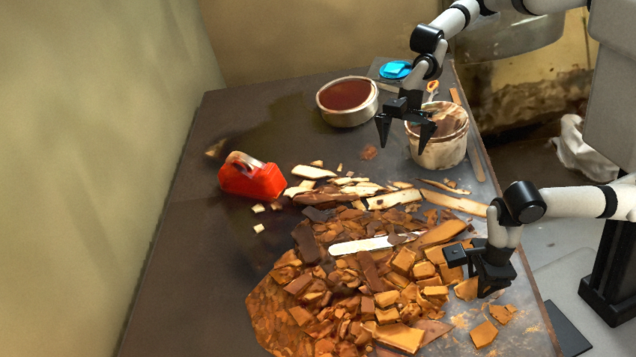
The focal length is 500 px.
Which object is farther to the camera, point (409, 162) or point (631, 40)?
point (409, 162)

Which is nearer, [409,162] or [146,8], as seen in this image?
[409,162]

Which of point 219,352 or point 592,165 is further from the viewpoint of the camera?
point 592,165

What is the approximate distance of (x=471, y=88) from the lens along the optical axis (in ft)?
7.674

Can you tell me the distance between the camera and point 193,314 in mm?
1186

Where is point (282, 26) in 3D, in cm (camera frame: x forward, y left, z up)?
(221.0, 15.3, 66.6)

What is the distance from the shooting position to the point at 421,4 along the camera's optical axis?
211.1 cm

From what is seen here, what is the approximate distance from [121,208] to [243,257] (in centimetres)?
36.2

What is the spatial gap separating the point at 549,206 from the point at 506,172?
161.9cm

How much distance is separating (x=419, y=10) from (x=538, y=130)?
3.057ft

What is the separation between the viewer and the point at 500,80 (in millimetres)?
2356

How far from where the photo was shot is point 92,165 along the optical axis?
4.125 ft

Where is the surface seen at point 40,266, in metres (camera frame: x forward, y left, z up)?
(1.037, 0.554, -0.176)

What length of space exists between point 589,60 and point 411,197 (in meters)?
1.560

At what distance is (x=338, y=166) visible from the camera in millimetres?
1473

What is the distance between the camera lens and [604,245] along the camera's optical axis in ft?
4.733

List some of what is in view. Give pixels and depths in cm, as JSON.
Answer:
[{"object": "dark flat slab", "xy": [305, 242], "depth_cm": 120.4}, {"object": "metal tin", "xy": [347, 98], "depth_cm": 162.4}, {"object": "pointed brown shard", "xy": [430, 328], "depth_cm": 103.0}, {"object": "red tape dispenser", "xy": [231, 174], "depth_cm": 143.2}, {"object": "big golden-yellow block", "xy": [398, 332], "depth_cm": 102.6}, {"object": "long golden-brown bar", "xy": [452, 227], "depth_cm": 118.7}]

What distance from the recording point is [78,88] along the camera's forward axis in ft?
4.073
